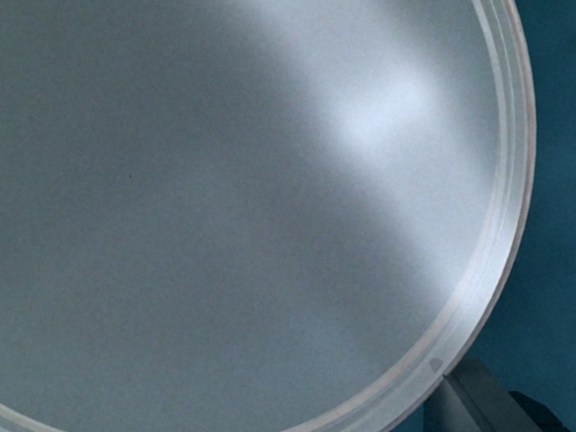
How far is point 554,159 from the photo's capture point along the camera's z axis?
116 millimetres

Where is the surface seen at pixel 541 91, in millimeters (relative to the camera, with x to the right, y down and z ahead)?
(42, -21, 112)

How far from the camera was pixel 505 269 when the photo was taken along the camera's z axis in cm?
8.5

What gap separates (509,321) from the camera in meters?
0.125

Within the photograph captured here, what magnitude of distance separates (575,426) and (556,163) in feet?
0.175

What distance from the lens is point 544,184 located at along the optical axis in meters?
0.117

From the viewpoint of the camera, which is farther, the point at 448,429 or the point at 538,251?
the point at 538,251

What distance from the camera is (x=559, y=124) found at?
11.4 centimetres

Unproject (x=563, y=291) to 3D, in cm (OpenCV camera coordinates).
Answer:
(5.0, 1.4, 12.3)

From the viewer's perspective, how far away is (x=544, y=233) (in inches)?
4.71

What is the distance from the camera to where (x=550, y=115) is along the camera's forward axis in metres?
0.114

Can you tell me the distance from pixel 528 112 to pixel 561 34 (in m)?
0.039

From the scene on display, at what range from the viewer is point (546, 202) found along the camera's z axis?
0.387 feet

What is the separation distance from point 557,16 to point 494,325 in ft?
0.181

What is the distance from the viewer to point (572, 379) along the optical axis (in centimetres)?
12.8

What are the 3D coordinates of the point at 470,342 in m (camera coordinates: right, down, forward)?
(0.024, 0.016, 0.088)

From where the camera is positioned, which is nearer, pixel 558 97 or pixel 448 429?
pixel 448 429

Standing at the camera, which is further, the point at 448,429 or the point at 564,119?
the point at 564,119
